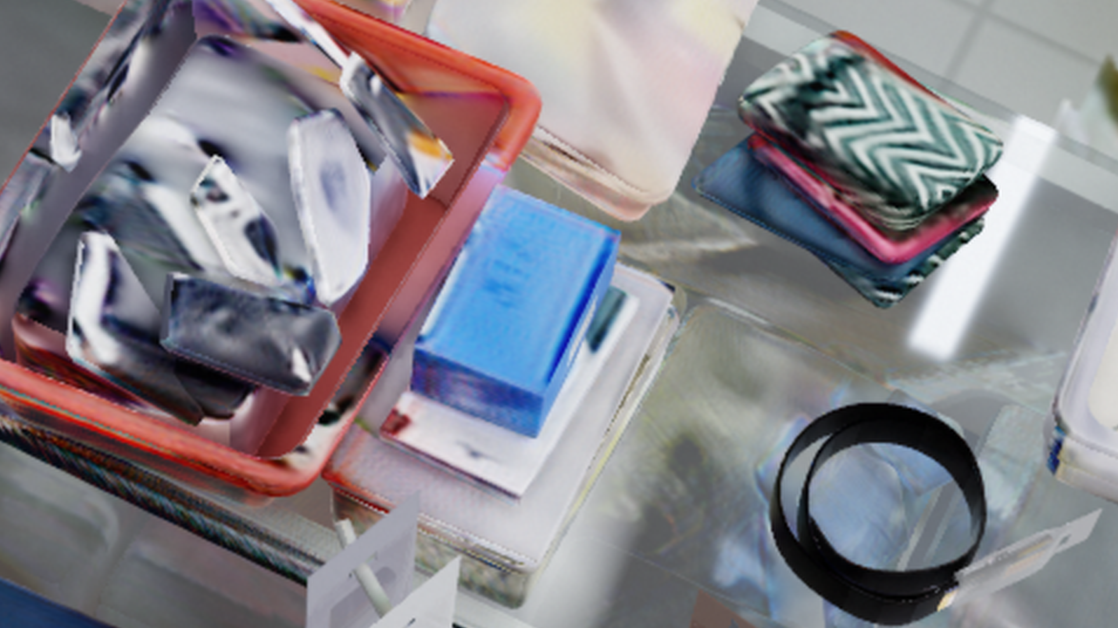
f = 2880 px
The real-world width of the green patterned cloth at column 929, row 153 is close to 0.17 m.
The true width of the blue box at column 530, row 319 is 0.10 m.
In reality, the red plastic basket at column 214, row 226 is 0.27 m wide.
